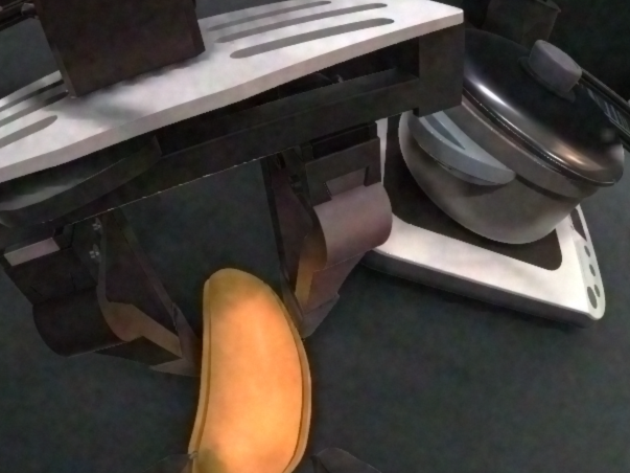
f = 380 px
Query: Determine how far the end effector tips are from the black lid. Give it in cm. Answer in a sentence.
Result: The black lid is located 16.7 cm from the end effector's fingertips.
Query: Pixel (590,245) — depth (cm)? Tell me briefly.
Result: The z-distance from the camera to pixel (590,245) is 18.5 cm.
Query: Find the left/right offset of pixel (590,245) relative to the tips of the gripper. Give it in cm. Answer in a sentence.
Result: The left-right offset of pixel (590,245) with respect to the end effector is 22.1 cm right.
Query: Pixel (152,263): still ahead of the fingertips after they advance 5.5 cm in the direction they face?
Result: yes
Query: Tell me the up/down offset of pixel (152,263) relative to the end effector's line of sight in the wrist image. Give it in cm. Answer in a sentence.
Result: To line the gripper up with pixel (152,263) in its own frame, it must move 2.9 cm up.
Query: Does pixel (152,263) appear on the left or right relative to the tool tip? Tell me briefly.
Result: Pixel (152,263) is positioned to the gripper's left.
